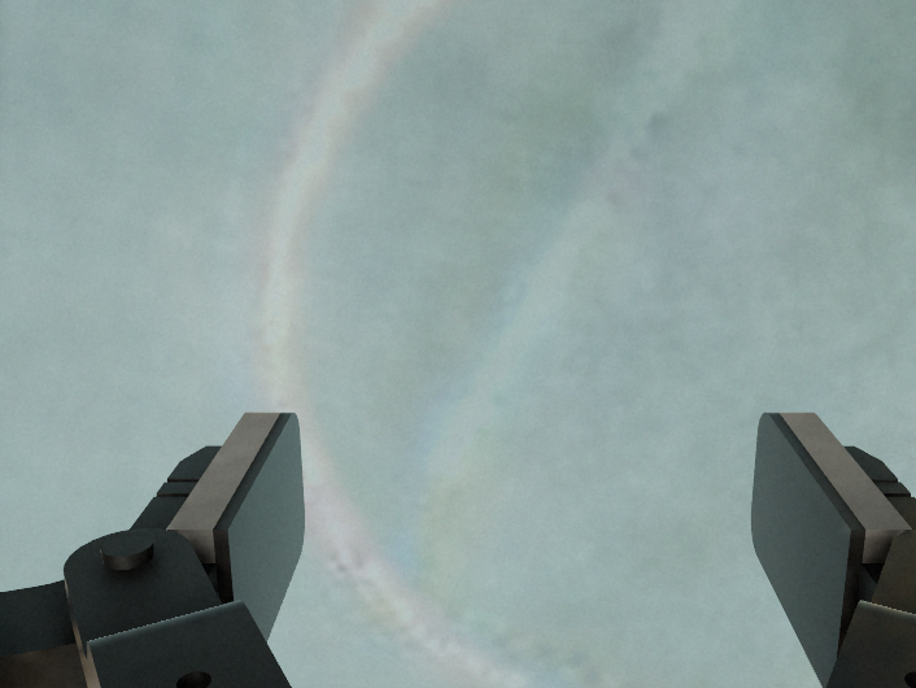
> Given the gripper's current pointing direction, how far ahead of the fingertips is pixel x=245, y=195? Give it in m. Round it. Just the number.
0.10
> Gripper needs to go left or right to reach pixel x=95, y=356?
left
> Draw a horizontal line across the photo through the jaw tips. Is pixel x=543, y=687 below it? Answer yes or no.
yes
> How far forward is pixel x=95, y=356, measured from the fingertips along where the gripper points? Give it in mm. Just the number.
96
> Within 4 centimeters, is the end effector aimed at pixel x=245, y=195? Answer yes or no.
no
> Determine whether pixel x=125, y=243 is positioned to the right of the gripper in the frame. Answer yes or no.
no
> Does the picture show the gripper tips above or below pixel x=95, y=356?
below
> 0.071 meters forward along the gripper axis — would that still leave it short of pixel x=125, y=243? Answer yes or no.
yes
